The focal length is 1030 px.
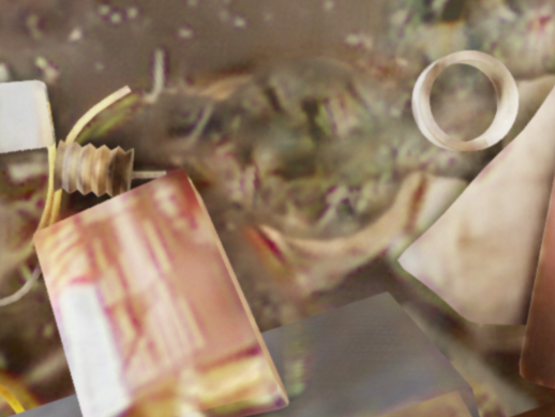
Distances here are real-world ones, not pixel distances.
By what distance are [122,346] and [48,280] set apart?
3.4 cm

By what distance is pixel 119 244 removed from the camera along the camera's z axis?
262mm

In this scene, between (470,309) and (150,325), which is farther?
(470,309)

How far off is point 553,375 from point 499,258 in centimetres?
3.6

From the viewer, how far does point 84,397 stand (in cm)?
23.5

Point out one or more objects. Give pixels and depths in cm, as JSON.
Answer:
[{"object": "copper coloured box", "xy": [131, 361], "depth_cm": 23.7}, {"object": "cream ring", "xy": [422, 110], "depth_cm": 28.7}, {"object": "short spring", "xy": [101, 167], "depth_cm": 27.9}]

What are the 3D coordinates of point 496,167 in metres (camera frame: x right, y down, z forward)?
(0.060, -0.011, 0.280)

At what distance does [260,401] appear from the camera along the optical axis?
0.724 feet

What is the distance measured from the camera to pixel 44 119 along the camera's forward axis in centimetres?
28.6

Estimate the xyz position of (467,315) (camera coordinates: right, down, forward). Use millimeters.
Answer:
(53, 30, 283)

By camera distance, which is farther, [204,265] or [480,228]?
[480,228]

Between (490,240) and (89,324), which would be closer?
(89,324)

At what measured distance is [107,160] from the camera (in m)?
0.281

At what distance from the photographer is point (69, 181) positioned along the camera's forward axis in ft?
0.918

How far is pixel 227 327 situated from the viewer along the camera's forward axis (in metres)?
0.234

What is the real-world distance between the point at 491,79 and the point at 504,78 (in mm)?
11

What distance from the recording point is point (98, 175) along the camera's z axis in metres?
0.279
